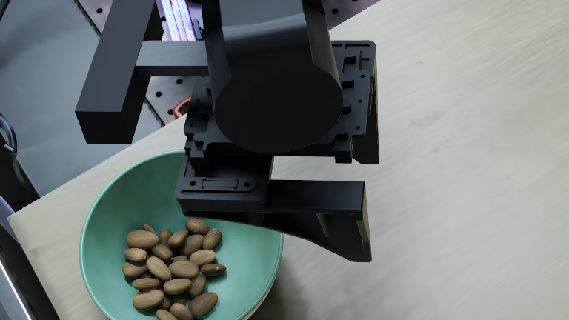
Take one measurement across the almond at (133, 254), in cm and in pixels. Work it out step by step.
Actual size ≈ 1.8 cm
Edge pixels: (124, 254), (147, 254)
Apparent size = 147 - 124 = 23 px
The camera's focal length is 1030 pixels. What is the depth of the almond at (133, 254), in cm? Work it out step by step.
Distance from the camera = focal length × actual size / apparent size = 1030 × 1.8 / 23 = 80.6 cm
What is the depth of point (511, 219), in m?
0.808
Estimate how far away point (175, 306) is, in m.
0.780
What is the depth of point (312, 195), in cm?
55.1
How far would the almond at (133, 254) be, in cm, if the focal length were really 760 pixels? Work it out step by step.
Distance from the camera = focal length × actual size / apparent size = 760 × 1.8 / 23 = 59.5 cm
